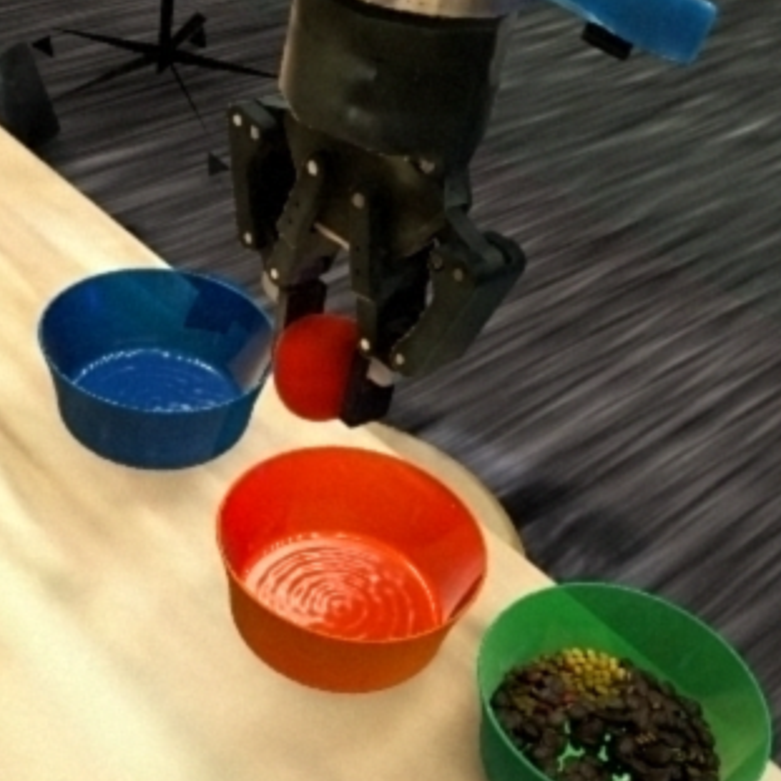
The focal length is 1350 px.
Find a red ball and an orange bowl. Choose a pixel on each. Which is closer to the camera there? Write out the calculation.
Red ball: at (310, 385), depth ≈ 53.3 cm
Orange bowl: at (410, 558), depth ≈ 65.0 cm
Compare the depths: 53.3 < 65.0
Closer to the camera: red ball
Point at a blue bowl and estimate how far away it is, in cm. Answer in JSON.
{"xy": [169, 403], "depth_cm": 71.4}
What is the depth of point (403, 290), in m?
0.502
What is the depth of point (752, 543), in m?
2.198
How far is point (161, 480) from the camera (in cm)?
67.5
